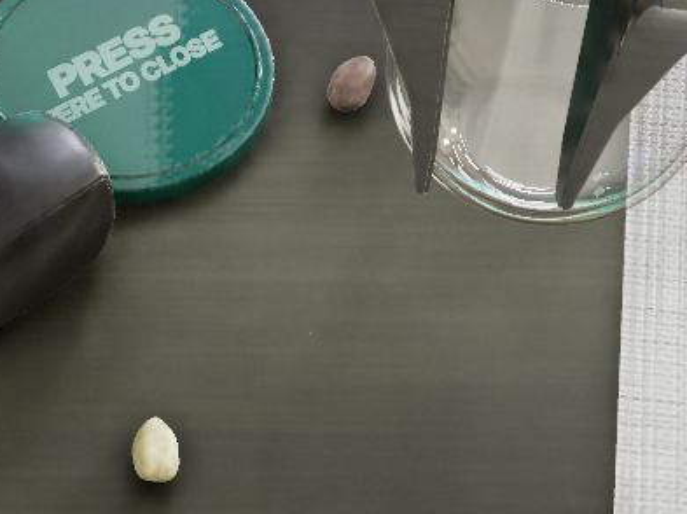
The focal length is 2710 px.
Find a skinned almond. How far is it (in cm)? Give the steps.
Pixel: (159, 457)
Edge pixels: (133, 450), (178, 450)
Apparent span = 178 − 133 = 45 px
Real span ≈ 1.2 cm
Distance from the camera = focal length × real span / apparent span = 2710 × 1.2 / 45 = 72.3 cm
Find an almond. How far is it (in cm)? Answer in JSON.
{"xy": [341, 86], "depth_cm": 78.4}
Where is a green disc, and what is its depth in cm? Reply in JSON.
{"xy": [119, 65], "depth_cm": 78.9}
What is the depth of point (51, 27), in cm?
79.8
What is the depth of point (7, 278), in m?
0.721
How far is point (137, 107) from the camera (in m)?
0.781
